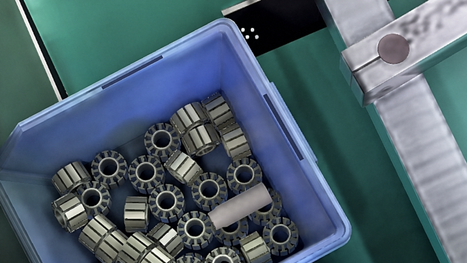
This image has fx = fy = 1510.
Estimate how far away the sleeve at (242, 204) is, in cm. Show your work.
Physical span ≈ 3.1 cm
Opposite edges: (211, 221), (268, 191)
Span in the image = √((268 - 211)² + (221 - 191)²) = 64 px
Distance = focal length × physical span / span in the image = 1510 × 3.1 / 64 = 73.1 cm
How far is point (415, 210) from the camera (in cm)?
73.0
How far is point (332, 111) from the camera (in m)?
0.767
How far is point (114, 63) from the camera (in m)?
0.774
